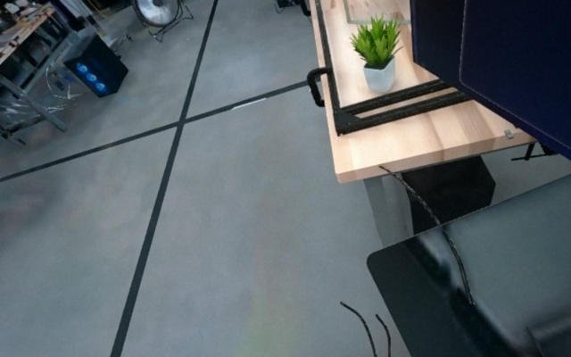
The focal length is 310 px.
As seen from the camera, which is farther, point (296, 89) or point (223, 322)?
point (296, 89)

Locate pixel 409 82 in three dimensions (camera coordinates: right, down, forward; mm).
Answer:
(295, -229, 734)

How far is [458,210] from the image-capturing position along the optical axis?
0.949 meters

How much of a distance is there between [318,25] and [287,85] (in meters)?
1.358

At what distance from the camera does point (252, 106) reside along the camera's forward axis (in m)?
2.349

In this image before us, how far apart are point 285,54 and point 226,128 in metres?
0.870

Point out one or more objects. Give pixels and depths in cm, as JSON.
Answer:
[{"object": "green potted plant", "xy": [380, 51], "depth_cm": 66.6}]

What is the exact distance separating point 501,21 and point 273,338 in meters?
1.370

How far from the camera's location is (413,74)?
0.744 meters

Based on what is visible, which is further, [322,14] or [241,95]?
[241,95]

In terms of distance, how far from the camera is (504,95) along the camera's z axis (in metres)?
0.224

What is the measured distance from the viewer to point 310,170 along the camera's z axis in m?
1.769

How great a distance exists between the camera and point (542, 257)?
310 mm

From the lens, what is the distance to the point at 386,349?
1135 millimetres

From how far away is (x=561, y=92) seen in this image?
182mm

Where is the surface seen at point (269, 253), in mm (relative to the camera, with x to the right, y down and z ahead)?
(-79, 381, 1549)

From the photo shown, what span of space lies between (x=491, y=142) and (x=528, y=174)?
98.0 cm

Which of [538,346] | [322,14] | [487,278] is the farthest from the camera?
[322,14]
